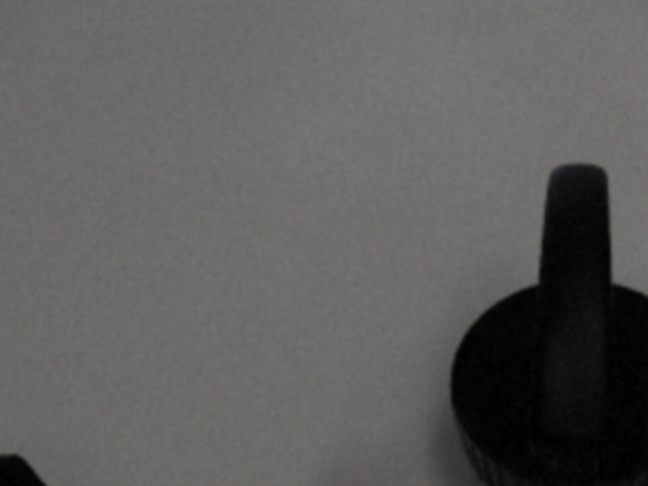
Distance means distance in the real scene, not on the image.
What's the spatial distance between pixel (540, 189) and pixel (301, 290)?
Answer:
roughly 10.2 centimetres
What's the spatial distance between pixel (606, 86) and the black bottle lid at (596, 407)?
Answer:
roughly 25.2 centimetres
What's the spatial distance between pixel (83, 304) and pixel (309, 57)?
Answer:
roughly 20.0 centimetres
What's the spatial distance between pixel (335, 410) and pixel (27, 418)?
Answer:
roughly 9.2 centimetres
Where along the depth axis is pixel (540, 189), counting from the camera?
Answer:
roughly 26.6 centimetres
